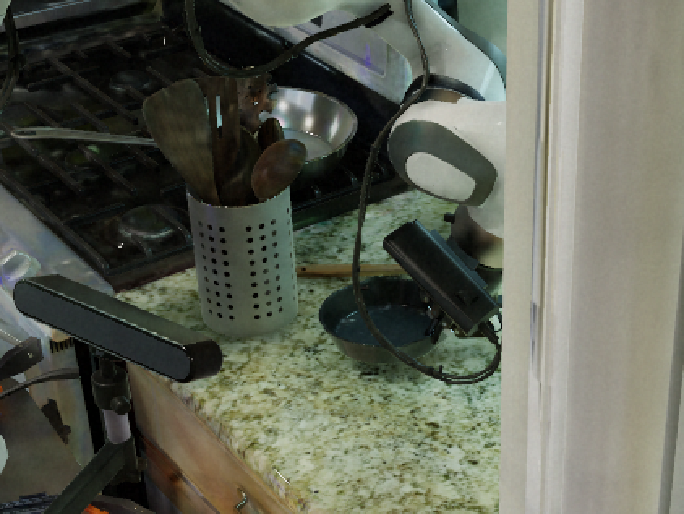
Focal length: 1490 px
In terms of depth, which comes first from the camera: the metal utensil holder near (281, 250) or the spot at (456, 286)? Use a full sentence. Between the metal utensil holder near (281, 250) and the spot at (456, 286), the one that comes first in depth is the spot at (456, 286).
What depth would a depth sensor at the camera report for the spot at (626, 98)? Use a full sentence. Relative to the camera, the spot at (626, 98) sits at a depth of 0.90 metres.
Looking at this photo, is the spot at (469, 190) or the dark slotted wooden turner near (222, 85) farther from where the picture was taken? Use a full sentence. Of the spot at (469, 190) and the dark slotted wooden turner near (222, 85), the one sitting further away is the dark slotted wooden turner near (222, 85).
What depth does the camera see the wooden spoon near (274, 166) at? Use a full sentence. The z-distance from the camera to the wooden spoon near (274, 166) is 1.69 metres.
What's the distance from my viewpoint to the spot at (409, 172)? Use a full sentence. In this image, the depth of the spot at (409, 172) is roughly 1.45 metres.
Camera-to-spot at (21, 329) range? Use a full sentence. In this image, the depth of the spot at (21, 329) is roughly 1.94 metres.
